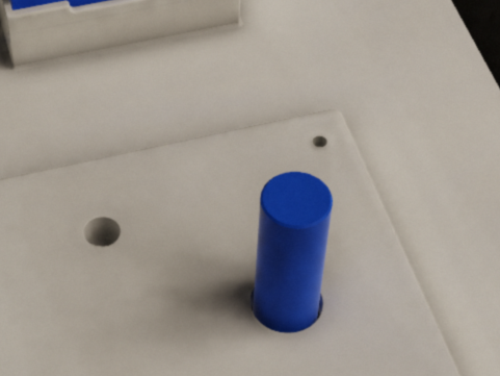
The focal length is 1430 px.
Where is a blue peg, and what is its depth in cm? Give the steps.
Pixel: (300, 198)
Opposite edges: (256, 250), (325, 254)
Size in the image = √((325 − 256)² + (254 − 250)²) = 69 px
Actual size ≈ 1.5 cm
Depth = focal length × actual size ÷ size in the image = 1430 × 1.5 ÷ 69 = 31.1 cm
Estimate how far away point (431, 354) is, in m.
0.334
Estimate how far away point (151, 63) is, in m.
0.400
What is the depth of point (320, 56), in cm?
40.2
